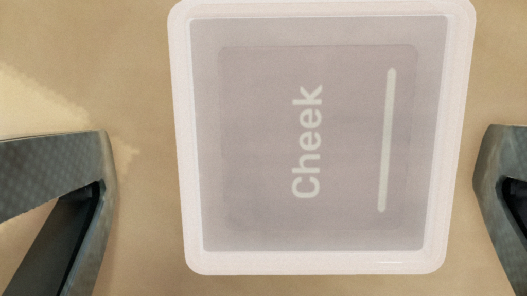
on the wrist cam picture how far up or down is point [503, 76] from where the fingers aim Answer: 15 mm up
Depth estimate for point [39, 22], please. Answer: ~80 mm
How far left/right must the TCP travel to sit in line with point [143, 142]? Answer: 33 mm left
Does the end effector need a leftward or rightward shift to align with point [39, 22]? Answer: Left
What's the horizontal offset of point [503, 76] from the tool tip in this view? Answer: 41 mm right
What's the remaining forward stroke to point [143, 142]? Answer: ~8 mm
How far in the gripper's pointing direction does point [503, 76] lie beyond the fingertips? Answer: ~9 mm
